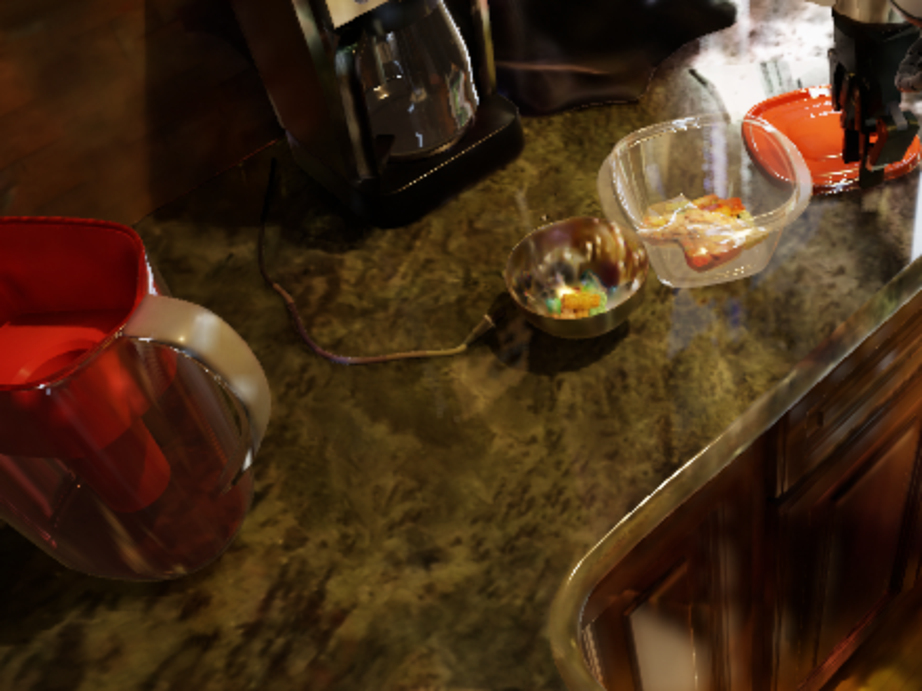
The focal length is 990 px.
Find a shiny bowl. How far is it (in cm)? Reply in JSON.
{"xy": [599, 263], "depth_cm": 87.6}
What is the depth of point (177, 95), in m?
1.023
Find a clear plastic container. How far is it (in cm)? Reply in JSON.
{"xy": [708, 166], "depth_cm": 91.6}
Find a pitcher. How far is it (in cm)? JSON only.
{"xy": [164, 452], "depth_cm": 64.1}
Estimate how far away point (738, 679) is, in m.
1.095
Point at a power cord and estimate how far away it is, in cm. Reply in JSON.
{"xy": [482, 332], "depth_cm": 84.6}
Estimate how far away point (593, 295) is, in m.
0.849
